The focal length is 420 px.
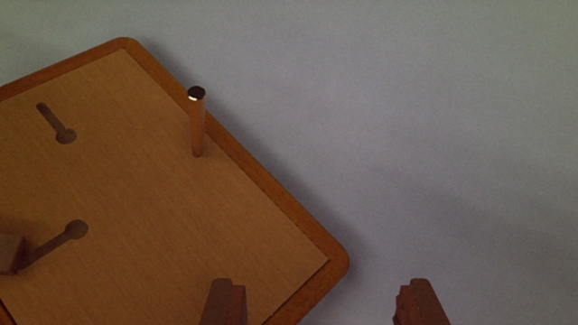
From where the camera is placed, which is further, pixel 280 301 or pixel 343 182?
pixel 343 182

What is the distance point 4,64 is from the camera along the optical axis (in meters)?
0.28

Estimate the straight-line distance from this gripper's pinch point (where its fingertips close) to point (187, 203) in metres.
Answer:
0.10

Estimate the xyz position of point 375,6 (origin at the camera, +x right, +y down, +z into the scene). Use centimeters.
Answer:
(4.1, -7.3, 19.6)

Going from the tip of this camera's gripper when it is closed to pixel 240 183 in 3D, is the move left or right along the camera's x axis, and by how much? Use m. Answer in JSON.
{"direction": "left", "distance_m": 0.029}

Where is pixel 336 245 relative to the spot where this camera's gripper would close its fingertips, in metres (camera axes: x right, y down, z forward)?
(0.014, 0.004, 0.085)

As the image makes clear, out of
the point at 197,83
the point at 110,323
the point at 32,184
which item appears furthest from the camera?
the point at 197,83

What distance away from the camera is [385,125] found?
0.631ft

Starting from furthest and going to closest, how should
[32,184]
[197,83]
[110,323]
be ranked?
[197,83], [32,184], [110,323]

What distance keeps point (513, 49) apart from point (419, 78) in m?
0.04

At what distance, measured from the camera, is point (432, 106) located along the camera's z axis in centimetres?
18.6

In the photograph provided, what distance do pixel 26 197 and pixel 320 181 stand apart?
126 millimetres

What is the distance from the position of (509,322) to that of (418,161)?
76 mm

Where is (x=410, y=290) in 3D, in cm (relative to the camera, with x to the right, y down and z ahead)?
(2.7, 2.8, 9.1)

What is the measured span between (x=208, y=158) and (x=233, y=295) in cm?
11.1

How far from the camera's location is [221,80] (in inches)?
8.76

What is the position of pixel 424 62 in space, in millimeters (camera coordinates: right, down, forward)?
(61, -45, 188)

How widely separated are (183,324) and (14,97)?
0.13m

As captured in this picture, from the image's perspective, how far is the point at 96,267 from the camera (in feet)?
0.52

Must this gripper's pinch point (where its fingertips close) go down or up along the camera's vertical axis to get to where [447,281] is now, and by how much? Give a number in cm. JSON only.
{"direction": "down", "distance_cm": 1.9}

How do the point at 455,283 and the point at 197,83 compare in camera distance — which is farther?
the point at 197,83

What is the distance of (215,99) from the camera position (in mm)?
223

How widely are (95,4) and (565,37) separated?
0.25 metres

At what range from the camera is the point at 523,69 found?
17.4 cm

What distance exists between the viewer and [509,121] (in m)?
0.17

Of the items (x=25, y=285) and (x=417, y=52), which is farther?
(x=417, y=52)

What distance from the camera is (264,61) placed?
21.5cm
